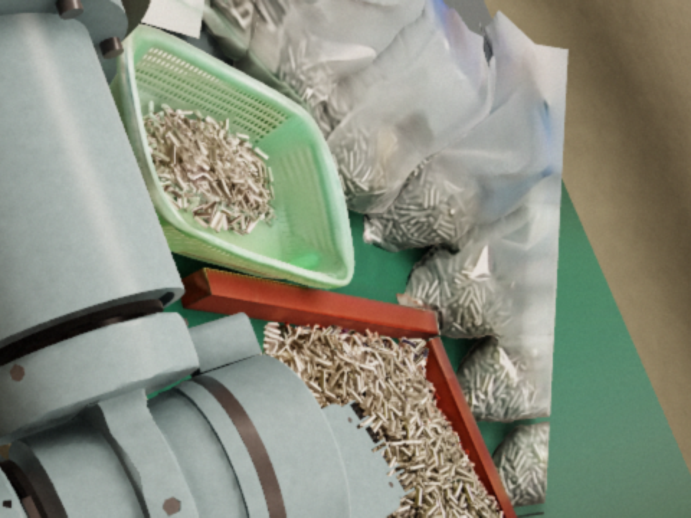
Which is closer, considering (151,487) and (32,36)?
(151,487)

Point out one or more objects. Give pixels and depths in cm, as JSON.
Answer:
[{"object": "green perforated basket", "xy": [307, 203], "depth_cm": 130.3}, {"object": "red brown bar", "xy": [405, 323], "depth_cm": 139.3}]

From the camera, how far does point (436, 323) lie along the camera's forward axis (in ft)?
4.762

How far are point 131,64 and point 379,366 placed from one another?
425mm

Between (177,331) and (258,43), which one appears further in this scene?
(258,43)

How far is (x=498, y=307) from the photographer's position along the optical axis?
147.6 centimetres

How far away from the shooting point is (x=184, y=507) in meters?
0.464

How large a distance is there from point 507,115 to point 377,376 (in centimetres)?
36.2

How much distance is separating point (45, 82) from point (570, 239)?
1506 millimetres

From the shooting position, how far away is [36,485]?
48.1cm

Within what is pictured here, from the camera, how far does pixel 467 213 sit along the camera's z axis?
1479 mm

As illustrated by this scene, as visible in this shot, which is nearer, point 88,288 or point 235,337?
point 88,288

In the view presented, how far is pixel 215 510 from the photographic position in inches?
18.76

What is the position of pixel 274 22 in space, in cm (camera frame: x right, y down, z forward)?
(-7.7, -25.5, 132.7)

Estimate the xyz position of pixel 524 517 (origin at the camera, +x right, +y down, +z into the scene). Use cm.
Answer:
(21.7, 31.3, 149.1)

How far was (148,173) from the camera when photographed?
3.413 ft

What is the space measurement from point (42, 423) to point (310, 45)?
2.986 ft

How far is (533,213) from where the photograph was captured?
4.825ft
